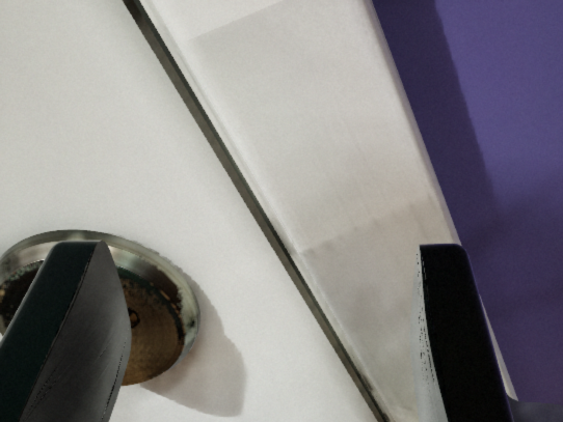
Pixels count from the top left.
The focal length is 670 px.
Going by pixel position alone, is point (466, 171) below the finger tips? No.
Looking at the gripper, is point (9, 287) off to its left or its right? Left.
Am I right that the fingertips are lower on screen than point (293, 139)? Yes.
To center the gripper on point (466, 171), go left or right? Right.
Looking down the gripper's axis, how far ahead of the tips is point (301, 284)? 8.2 centimeters.
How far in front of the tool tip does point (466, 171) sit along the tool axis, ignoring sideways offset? 7.5 centimeters.
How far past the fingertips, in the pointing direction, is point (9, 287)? 6.7 centimeters.
